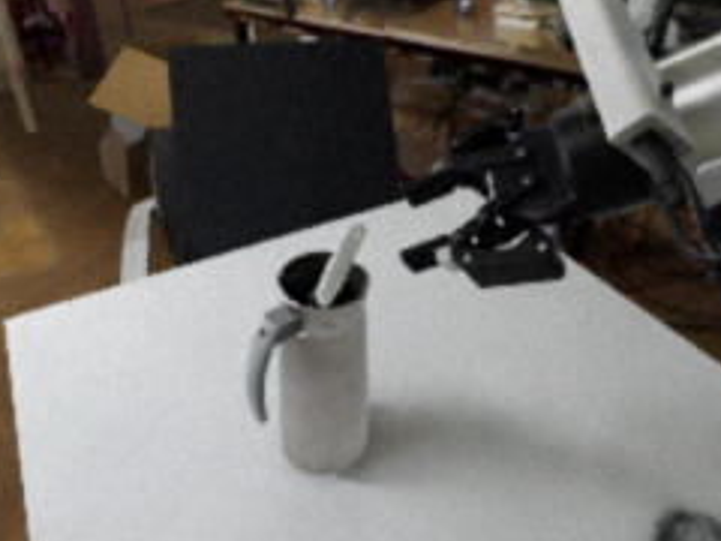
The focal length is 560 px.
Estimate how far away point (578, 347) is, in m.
0.77
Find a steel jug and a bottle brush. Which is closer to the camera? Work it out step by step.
Steel jug: pixel (325, 419), depth ≈ 54.3 cm
Bottle brush: pixel (331, 272), depth ≈ 43.8 cm
Comparison: 43.8 < 54.3
Closer to the camera: bottle brush
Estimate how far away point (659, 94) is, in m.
0.25
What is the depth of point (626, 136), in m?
0.24
